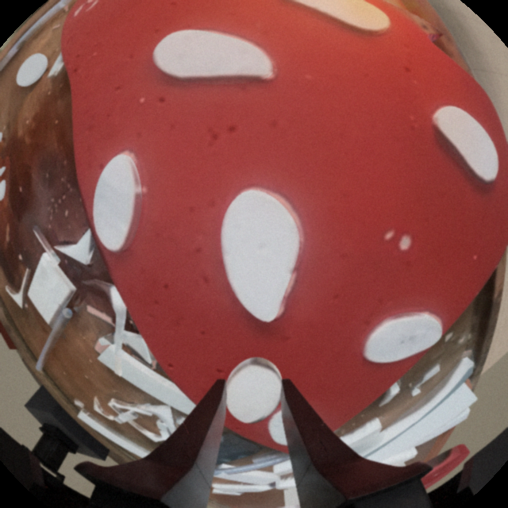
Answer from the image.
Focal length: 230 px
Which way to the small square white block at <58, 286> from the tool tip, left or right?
Left.
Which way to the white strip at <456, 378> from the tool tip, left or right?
Right.
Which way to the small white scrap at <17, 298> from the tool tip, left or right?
Left.
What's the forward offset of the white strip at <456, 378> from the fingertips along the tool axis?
About 1.7cm.
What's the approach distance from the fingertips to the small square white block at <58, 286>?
About 2.7cm.
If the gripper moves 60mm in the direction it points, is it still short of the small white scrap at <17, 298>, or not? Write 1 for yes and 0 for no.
0
